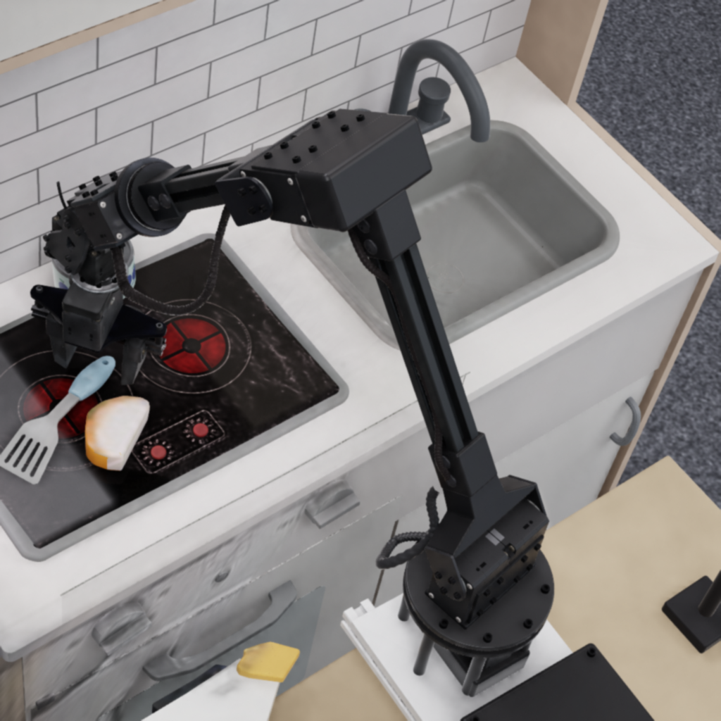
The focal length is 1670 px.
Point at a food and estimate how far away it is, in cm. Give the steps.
Location: (126, 422)
Opposite edges: (93, 463), (128, 396)
Size in the image = sqrt((128 - 93)^2 + (463 - 396)^2) = 76 px
Real size: about 5.7 cm
Distance from the camera = focal length * real size / size in the image = 1670 * 5.7 / 76 = 125.2 cm
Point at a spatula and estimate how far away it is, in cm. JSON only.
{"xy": [46, 427], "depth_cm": 121.4}
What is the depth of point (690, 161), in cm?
226.8
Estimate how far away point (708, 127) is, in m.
2.31
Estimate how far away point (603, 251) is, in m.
1.41
